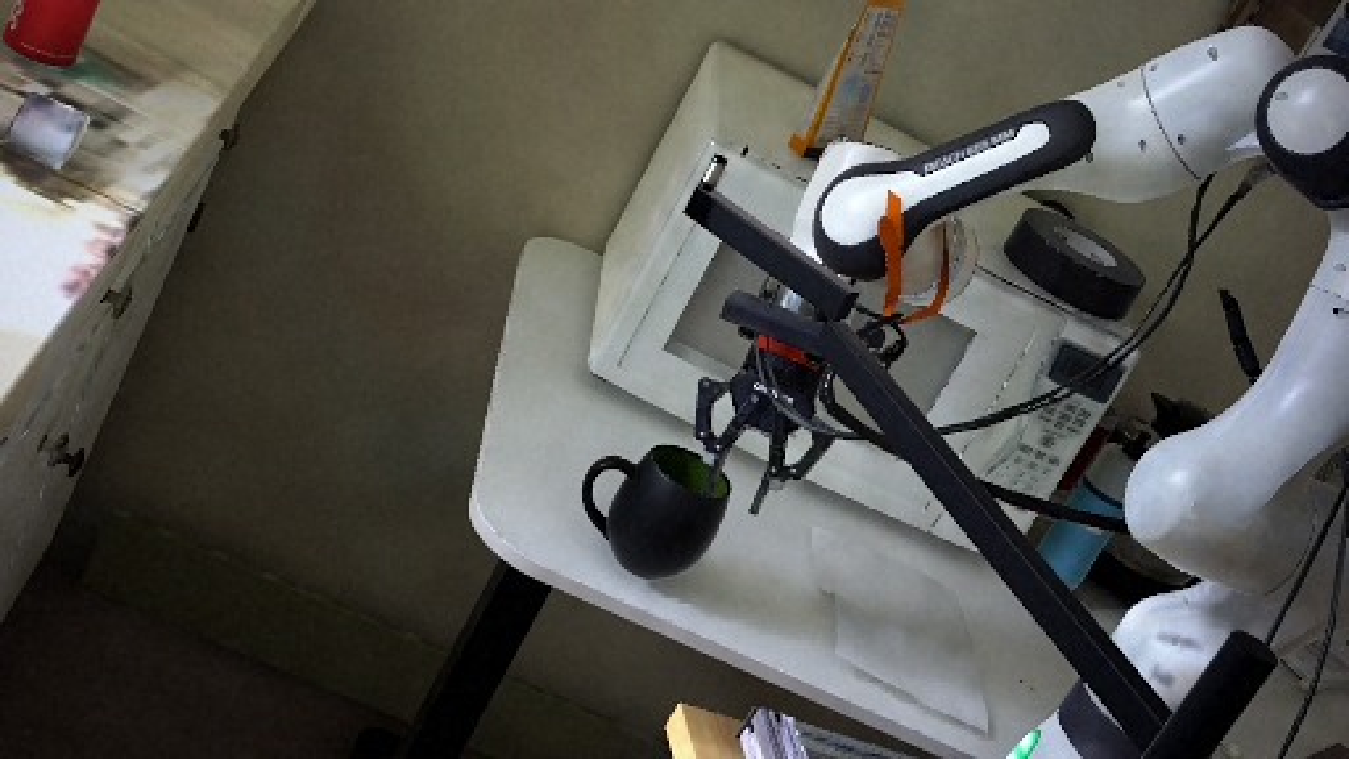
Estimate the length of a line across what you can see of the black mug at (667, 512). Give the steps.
Physical span ≈ 11.0 cm
Edges: (635, 464), (700, 561)
Apparent span = sqrt((700 - 635)^2 + (561 - 464)^2) = 117 px
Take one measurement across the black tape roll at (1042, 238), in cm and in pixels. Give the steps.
Physical span ≈ 15.5 cm
Edges: (1014, 228), (1135, 301)
Apparent span = sqrt((1135 - 1014)^2 + (301 - 228)^2) = 141 px
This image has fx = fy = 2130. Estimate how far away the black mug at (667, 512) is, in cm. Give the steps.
Depth = focal length * physical span / apparent span = 2130 * 11.0 / 117 = 200.3 cm
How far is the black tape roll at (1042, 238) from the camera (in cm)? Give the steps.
Depth = focal length * physical span / apparent span = 2130 * 15.5 / 141 = 234.1 cm
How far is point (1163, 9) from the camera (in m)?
2.551
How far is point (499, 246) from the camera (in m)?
2.685
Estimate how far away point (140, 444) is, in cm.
280.7
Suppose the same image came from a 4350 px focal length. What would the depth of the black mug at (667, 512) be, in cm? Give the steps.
Depth = focal length * physical span / apparent span = 4350 * 11.0 / 117 = 409.0 cm
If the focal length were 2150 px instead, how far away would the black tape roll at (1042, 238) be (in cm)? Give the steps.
Depth = focal length * physical span / apparent span = 2150 * 15.5 / 141 = 236.3 cm
